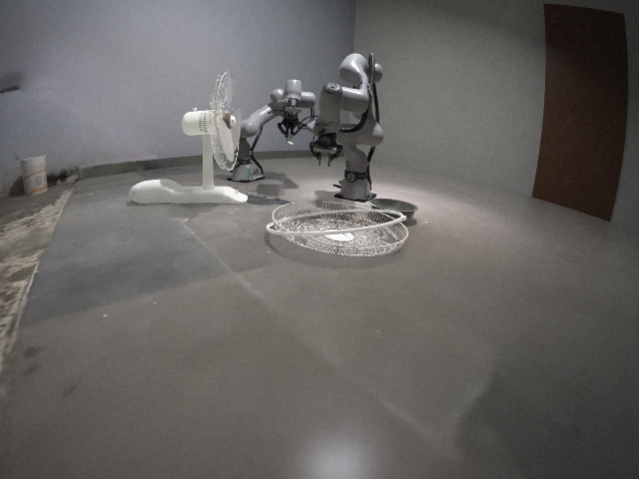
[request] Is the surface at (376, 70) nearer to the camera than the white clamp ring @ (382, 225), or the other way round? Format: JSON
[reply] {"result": "white clamp ring @ (382, 225)"}
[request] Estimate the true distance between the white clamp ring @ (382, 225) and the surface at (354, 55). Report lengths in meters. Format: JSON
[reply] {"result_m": 0.88}
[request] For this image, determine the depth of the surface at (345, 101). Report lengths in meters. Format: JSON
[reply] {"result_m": 1.06}
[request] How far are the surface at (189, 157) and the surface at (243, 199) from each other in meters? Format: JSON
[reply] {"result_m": 1.66}
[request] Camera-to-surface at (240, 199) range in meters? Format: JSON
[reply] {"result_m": 1.38}
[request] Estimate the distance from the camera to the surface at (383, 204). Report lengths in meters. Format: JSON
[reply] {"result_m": 1.37}
